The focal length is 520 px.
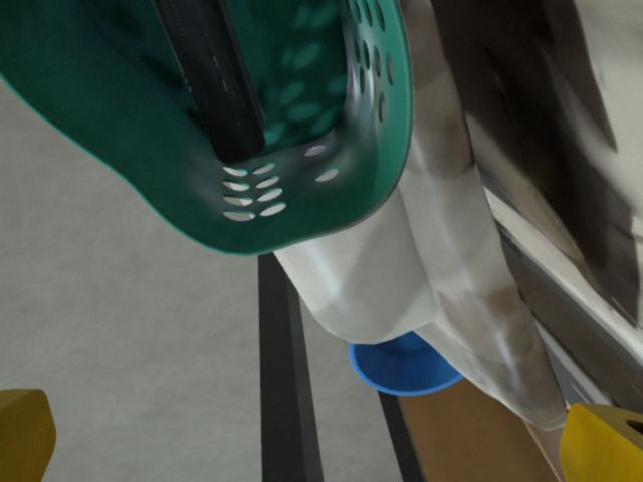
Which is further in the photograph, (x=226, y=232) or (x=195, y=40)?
(x=226, y=232)

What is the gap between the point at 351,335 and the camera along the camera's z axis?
46.0 cm

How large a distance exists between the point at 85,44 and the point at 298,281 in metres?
0.236

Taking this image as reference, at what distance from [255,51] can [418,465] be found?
1003mm

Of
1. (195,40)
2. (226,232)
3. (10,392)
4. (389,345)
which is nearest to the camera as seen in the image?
(10,392)

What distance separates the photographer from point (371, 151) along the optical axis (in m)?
0.292

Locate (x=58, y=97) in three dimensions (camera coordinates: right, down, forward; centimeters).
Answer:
(-12.1, -6.6, 24.0)

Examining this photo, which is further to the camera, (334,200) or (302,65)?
(302,65)

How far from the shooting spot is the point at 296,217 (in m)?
0.285

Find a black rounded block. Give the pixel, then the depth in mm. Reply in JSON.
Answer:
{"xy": [211, 72], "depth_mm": 264}

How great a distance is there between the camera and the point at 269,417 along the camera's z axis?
1.692 ft

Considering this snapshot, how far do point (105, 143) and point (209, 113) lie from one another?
5.5cm

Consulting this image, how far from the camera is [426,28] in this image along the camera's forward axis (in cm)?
31.3

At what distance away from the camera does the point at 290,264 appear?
425mm

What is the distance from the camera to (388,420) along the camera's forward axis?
48.00 inches

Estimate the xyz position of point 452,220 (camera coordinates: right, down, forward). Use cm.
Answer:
(9.2, -1.4, 36.6)

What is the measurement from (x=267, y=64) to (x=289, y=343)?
1.152 ft

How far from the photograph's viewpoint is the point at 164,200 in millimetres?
261
